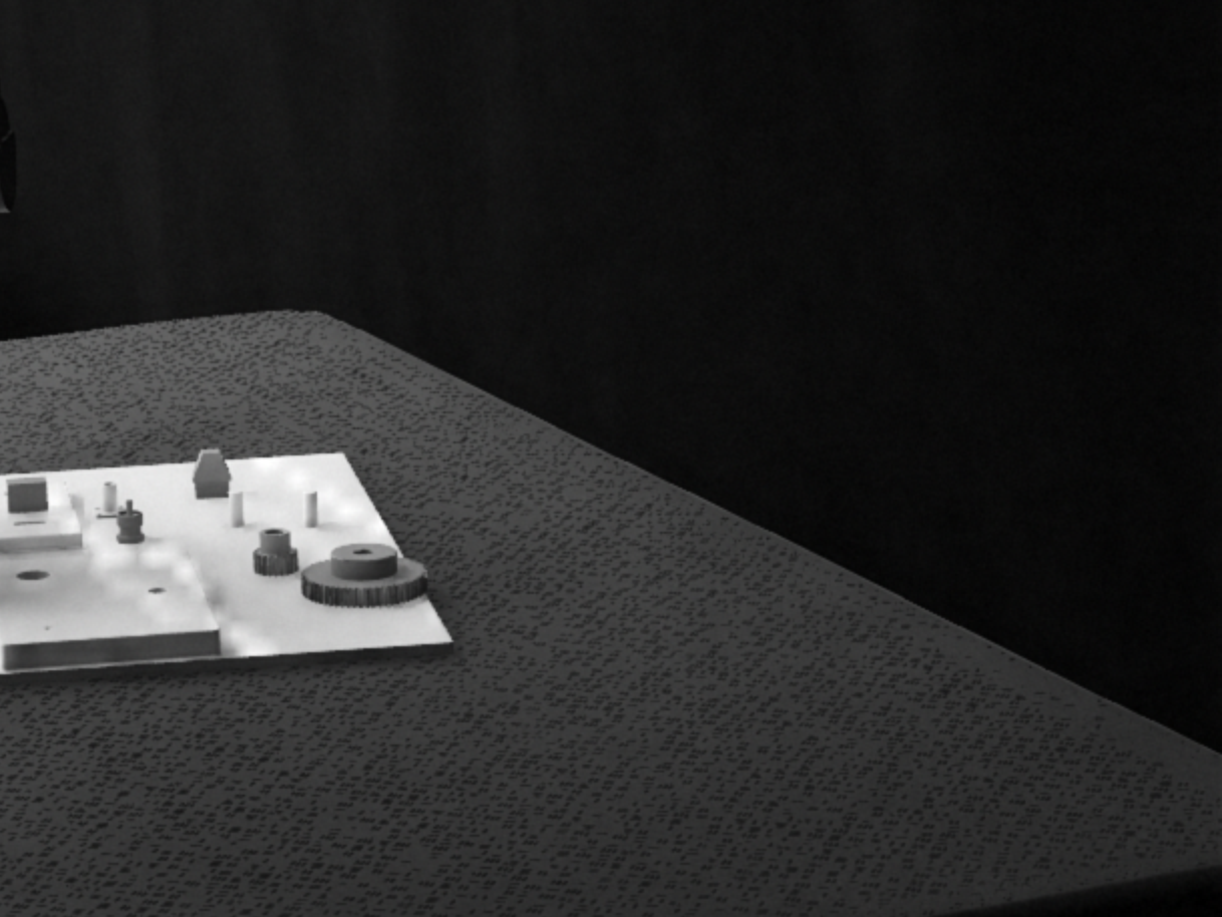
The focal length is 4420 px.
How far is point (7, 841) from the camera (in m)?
1.88
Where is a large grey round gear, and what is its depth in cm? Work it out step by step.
Pixel: (346, 586)
Endpoints: (301, 575), (426, 575)
Apparent span = 426 - 301 = 125 px
Real span: about 6.3 cm
Distance = focal length * real span / apparent span = 4420 * 6.3 / 125 = 222.8 cm
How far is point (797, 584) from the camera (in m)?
2.21
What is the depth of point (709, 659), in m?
2.09
